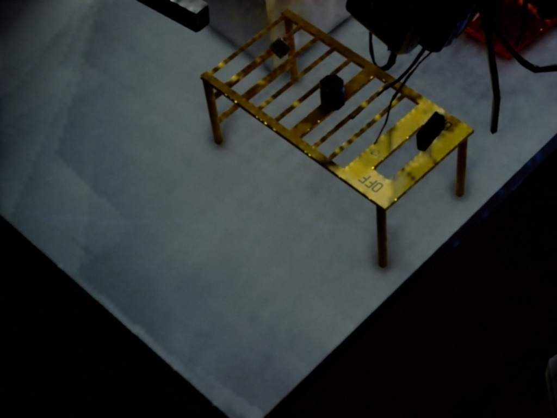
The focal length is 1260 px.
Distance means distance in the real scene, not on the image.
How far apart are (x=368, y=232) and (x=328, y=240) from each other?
0.036 meters

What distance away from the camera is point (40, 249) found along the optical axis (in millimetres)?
1107

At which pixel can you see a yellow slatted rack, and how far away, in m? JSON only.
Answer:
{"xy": [459, 133], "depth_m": 1.026}

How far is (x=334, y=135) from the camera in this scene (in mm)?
1156

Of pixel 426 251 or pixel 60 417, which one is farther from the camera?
pixel 60 417

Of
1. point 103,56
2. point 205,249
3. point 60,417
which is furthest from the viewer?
point 60,417

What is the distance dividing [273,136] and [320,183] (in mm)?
71

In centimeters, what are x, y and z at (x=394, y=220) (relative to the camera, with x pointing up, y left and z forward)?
(-1.0, -10.1, 109.3)

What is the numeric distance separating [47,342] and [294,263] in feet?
2.305

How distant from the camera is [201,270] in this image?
1.079m

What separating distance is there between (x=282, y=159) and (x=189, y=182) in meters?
0.087

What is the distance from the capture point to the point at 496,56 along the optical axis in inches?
47.13

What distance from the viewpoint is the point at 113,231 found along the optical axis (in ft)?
3.648

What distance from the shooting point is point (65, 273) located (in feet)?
3.580

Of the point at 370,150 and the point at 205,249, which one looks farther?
the point at 205,249

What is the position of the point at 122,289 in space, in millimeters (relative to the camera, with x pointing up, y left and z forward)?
(-69, 133, 1075)

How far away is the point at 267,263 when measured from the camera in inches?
42.45

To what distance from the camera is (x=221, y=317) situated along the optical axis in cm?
105.0
